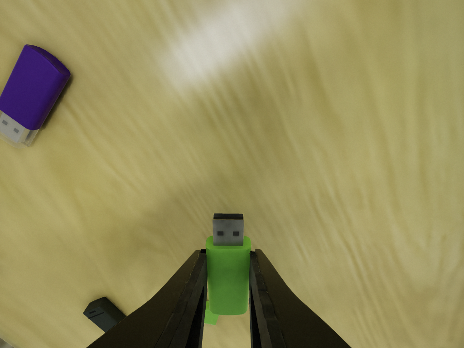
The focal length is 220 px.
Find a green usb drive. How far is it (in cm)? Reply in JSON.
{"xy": [230, 279], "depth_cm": 9.4}
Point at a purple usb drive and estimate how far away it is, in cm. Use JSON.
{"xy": [21, 97], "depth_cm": 10.9}
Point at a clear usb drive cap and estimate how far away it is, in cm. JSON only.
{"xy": [12, 129], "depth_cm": 11.5}
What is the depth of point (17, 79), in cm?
10.5
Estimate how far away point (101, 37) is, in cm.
10.5
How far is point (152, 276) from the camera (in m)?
0.17
